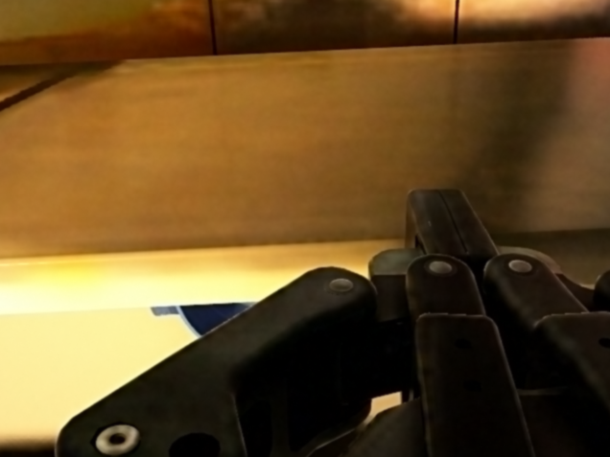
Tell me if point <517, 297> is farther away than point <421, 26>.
no
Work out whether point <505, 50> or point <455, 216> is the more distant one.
point <505, 50>
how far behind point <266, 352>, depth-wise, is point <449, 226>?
4.4 cm
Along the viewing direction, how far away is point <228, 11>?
103.3 cm
